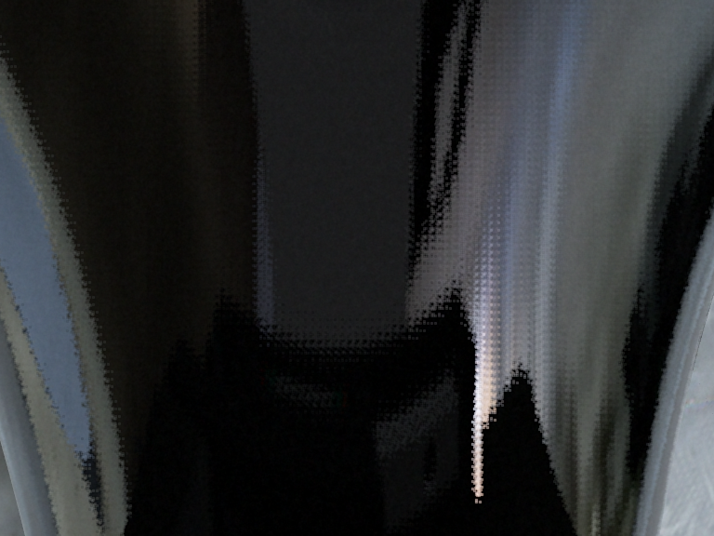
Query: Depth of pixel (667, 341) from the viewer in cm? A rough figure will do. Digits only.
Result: 5
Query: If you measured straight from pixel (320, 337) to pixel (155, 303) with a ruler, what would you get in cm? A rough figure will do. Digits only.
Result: 1
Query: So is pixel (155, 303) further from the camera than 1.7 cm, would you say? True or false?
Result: True.
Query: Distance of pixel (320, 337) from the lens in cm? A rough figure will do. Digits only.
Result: 4
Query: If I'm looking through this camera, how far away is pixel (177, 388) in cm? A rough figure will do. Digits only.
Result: 4
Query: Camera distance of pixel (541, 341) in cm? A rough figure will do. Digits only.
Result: 4
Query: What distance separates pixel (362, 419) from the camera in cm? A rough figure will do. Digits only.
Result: 4
